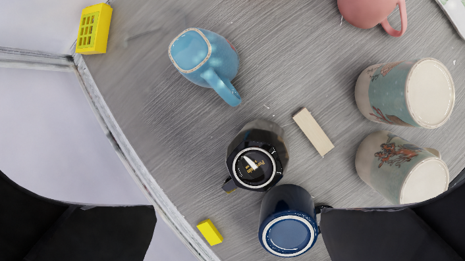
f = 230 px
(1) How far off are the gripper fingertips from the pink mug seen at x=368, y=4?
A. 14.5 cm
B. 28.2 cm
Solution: B
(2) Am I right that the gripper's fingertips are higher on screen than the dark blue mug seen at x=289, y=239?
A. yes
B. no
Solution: A
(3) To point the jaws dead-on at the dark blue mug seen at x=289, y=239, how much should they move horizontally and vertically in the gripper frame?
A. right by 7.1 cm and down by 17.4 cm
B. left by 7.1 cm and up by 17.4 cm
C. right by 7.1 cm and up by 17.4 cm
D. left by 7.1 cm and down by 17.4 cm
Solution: A
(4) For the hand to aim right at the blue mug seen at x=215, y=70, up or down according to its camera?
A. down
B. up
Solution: B
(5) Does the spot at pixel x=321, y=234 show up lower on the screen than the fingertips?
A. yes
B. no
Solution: A
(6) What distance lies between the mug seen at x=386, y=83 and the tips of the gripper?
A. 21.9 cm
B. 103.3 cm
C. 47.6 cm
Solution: A
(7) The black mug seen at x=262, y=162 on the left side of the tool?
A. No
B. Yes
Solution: A
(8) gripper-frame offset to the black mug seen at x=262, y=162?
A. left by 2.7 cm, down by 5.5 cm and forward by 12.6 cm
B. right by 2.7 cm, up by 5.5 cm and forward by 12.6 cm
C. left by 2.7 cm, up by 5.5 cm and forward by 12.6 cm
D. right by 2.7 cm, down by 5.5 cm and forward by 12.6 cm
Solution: D
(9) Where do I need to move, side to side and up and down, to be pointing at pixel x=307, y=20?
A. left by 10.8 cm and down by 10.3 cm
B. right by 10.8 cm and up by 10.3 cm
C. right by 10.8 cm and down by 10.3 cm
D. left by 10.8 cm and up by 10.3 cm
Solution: B
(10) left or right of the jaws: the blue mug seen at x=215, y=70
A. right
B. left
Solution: B
